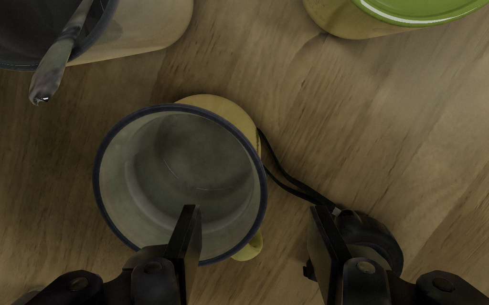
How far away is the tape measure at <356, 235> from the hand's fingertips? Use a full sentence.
Distance from the claw tips to the tape measure at <356, 235> is estimated at 0.122 metres.
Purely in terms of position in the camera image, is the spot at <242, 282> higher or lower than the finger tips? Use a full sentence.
In the camera image, the spot at <242, 282> appears lower than the finger tips.
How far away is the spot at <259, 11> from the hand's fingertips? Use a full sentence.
Distance from the claw tips to the spot at <259, 11> is estimated at 0.152 metres.
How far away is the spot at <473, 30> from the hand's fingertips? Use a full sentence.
Distance from the claw tips to the spot at <473, 30> is estimated at 0.202 metres.
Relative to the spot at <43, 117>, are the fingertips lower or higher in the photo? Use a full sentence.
In the photo, the fingertips appear lower than the spot at <43, 117>.
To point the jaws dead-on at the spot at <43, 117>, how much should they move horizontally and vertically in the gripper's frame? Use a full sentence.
Aligning the claw with the spot at <43, 117> in the gripper frame takes 0.168 metres left and 0.020 metres up.
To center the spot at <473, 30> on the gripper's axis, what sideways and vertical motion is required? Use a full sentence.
In the gripper's own frame, pointing the fingers straight at the spot at <473, 30> calls for a shift of 0.150 metres right and 0.085 metres up.
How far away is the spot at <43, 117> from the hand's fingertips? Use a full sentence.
Distance from the claw tips to the spot at <43, 117> is estimated at 0.213 metres.
